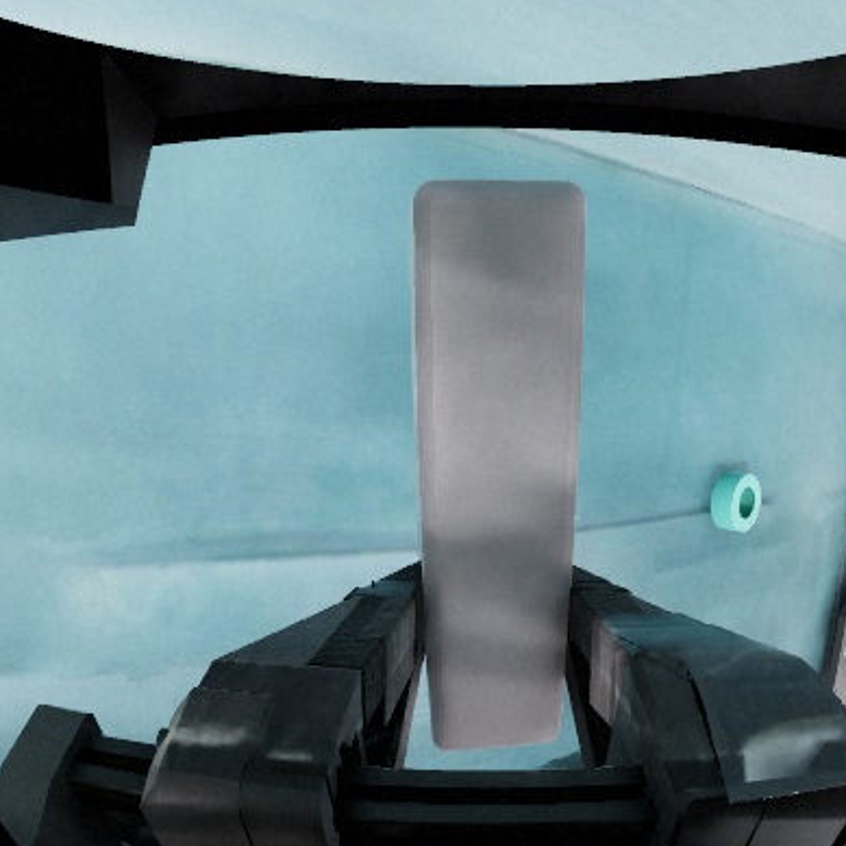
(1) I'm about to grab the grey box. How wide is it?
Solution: ~32 millimetres.
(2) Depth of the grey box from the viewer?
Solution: ~123 millimetres.
